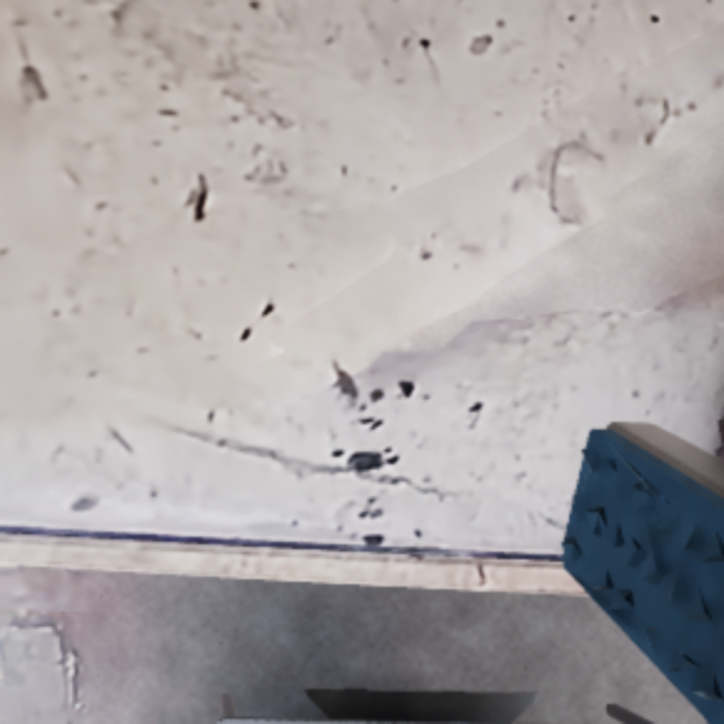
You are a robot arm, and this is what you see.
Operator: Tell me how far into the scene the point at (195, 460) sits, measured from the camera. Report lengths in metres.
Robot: about 0.344 m
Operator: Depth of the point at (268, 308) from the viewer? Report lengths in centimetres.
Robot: about 36.0 cm
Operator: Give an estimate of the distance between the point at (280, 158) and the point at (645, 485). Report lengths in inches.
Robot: about 12.1 in
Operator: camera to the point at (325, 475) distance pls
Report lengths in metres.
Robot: about 0.355 m
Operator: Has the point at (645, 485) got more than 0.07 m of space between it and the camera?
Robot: yep
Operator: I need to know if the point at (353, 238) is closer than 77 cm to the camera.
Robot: yep
